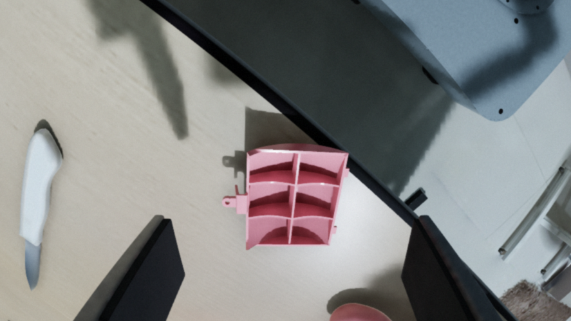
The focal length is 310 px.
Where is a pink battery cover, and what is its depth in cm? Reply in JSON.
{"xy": [271, 206], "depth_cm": 16.9}
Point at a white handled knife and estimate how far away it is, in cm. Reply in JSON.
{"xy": [34, 175], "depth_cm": 15.1}
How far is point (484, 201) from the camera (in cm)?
108.2
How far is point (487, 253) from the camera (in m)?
1.22
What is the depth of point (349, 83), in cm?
87.6
